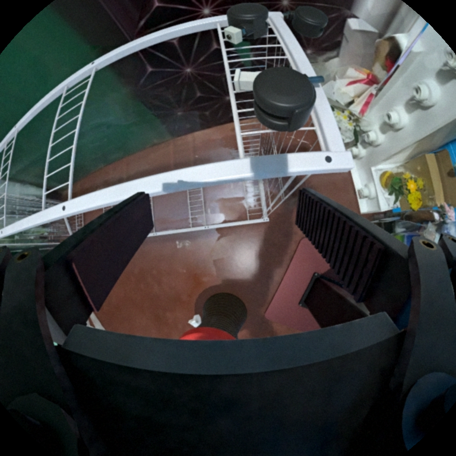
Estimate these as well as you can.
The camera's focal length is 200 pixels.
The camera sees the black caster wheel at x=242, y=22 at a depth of 14.1 cm.
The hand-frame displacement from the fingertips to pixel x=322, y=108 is 9.5 cm to the right, 7.8 cm up and 6.3 cm forward.
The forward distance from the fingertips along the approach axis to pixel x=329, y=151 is 4.2 cm.
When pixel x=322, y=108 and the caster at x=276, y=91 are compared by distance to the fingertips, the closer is the caster at x=276, y=91.
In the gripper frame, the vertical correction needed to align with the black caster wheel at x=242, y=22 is 19.8 cm up.
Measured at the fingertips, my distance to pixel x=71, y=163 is 23.1 cm.
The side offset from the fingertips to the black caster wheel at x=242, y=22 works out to 2.3 cm to the right.
